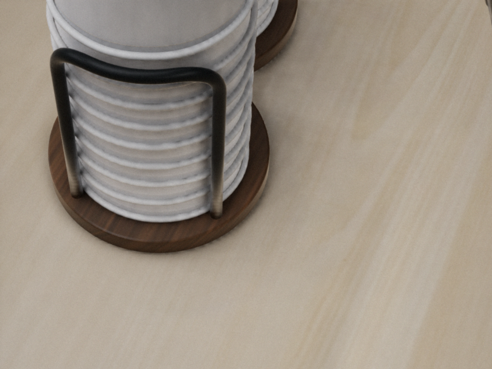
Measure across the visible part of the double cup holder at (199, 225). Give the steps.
Physical span ~ 11.0 cm
Edges: (48, 141), (267, 173)
Span in the image = sqrt((267 - 48)**2 + (173 - 141)**2) = 221 px
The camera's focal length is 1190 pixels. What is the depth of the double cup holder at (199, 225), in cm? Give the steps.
Depth = focal length * physical span / span in the image = 1190 * 11.0 / 221 = 59.2 cm
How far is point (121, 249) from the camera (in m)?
0.57
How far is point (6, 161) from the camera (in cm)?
59.6
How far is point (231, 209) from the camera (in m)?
0.57
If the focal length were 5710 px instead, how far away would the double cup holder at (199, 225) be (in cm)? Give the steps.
Depth = focal length * physical span / span in the image = 5710 * 11.0 / 221 = 284.2 cm
